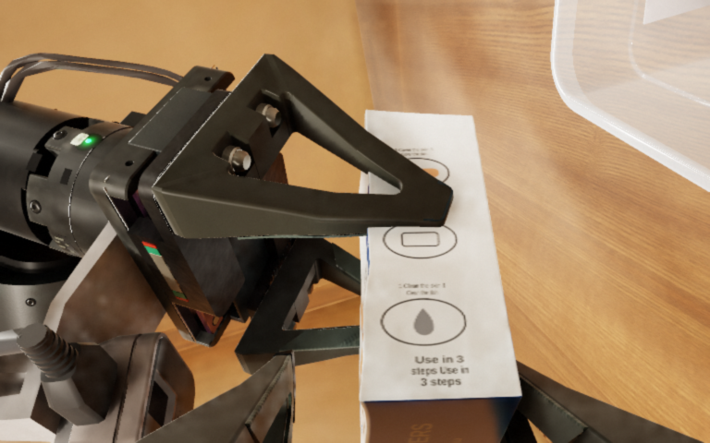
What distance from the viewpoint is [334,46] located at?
73.2 cm

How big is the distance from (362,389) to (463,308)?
0.033 metres

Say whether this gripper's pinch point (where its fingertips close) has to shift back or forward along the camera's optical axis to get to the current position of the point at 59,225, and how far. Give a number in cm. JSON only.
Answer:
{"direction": "forward", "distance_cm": 3.6}

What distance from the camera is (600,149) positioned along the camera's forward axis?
12.47 inches

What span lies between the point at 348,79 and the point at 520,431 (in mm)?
662

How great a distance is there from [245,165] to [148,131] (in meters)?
0.036

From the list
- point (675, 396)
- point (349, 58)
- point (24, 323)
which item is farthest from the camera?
point (349, 58)

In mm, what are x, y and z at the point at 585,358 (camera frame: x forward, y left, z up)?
(397, -173, -103)

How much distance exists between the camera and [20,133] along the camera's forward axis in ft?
0.670

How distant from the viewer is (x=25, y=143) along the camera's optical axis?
201 millimetres

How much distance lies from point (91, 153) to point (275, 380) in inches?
4.78

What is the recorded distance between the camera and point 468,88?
1.519 ft

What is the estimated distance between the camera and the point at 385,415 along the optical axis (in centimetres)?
12.4

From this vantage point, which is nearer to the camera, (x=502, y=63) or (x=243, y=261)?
(x=243, y=261)

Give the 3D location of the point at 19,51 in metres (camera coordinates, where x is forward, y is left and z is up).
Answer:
(0.639, 0.404, 0.206)

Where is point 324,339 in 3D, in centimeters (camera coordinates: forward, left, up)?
(20.9, 1.2, -4.7)

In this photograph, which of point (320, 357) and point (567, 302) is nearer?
point (320, 357)

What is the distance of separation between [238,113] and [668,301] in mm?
262

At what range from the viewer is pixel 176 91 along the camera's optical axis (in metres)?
0.179

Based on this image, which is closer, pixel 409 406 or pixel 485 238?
pixel 409 406

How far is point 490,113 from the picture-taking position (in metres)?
0.437

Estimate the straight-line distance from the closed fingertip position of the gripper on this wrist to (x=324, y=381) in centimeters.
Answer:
51.2

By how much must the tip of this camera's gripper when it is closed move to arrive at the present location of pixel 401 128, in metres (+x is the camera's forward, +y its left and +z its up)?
(0.019, -0.005, 0.077)

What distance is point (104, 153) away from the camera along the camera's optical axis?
0.638ft

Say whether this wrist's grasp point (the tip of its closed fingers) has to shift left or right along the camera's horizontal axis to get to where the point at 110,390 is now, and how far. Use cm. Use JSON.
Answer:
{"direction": "left", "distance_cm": 8.1}

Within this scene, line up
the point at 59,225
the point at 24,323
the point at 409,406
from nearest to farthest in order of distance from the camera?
the point at 409,406, the point at 59,225, the point at 24,323

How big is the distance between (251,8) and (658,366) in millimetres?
610
